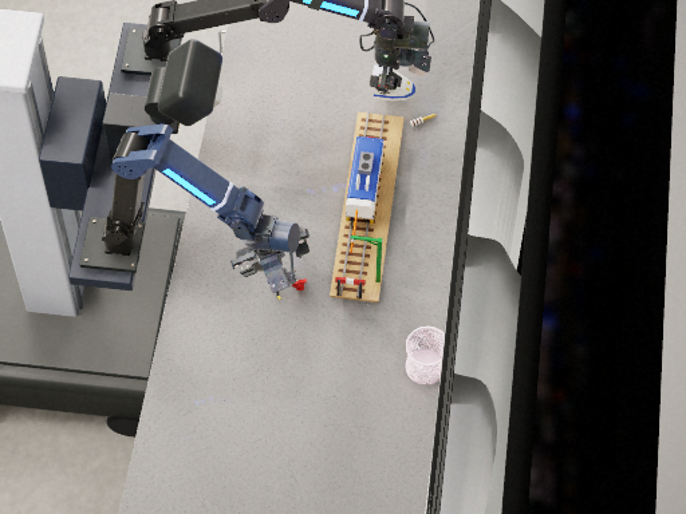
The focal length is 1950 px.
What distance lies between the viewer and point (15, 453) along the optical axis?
4.885 meters

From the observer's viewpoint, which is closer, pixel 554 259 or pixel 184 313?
pixel 554 259

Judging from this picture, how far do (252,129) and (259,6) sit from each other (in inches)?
14.49

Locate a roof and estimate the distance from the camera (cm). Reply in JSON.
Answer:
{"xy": [366, 166], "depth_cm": 423.1}

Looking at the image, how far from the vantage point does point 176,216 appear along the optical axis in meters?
4.947

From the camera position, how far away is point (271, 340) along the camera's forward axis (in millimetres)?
4148

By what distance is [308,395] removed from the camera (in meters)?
4.084

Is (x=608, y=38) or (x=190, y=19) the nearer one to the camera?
(x=608, y=38)

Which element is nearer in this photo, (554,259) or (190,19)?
(554,259)

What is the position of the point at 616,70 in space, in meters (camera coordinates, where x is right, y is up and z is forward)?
(0.378, 0.258, 2.688)

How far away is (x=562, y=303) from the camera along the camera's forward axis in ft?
11.046

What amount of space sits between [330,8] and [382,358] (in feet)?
2.464

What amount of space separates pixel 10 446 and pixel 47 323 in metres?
0.355

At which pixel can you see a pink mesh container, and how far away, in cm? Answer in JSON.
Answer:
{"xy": [424, 366], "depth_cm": 401.5}

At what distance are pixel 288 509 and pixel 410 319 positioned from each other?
50.7 centimetres

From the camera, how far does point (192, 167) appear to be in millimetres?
3757

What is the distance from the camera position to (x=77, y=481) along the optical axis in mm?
4849

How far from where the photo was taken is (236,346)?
4141 millimetres

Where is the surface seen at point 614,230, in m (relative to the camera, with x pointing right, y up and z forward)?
(0.342, 0.033, 2.452)
